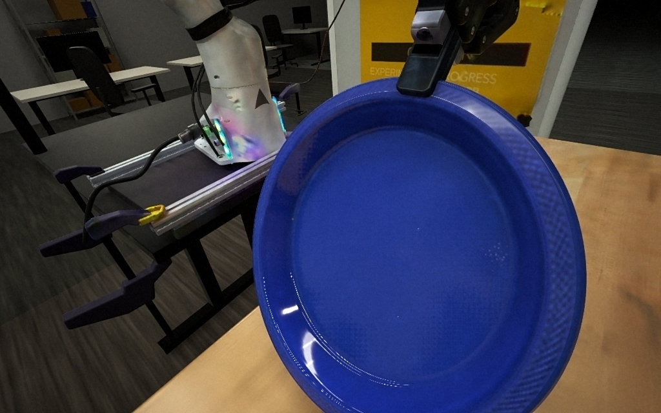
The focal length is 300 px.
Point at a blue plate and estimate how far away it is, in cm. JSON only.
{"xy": [480, 235], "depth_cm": 16.6}
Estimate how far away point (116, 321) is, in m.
1.555
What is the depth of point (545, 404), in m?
0.232
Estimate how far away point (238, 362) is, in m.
0.280
